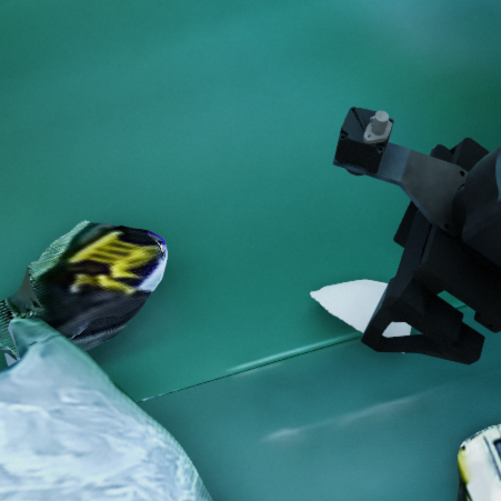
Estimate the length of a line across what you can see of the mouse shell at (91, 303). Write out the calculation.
Actual size ≈ 7.5 cm
Edge pixels: (40, 258), (121, 330)
Size in pixels = √((121 − 40)² + (330 − 258)²) = 108 px
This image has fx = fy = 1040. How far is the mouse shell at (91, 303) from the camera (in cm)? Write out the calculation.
Distance from the camera = focal length × actual size ÷ size in pixels = 1040 × 7.5 ÷ 108 = 72.2 cm
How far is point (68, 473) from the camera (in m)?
0.615
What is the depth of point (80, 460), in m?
0.615
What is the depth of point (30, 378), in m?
0.652
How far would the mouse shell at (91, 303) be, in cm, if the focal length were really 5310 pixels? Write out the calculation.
Distance from the camera = focal length × actual size ÷ size in pixels = 5310 × 7.5 ÷ 108 = 368.8 cm
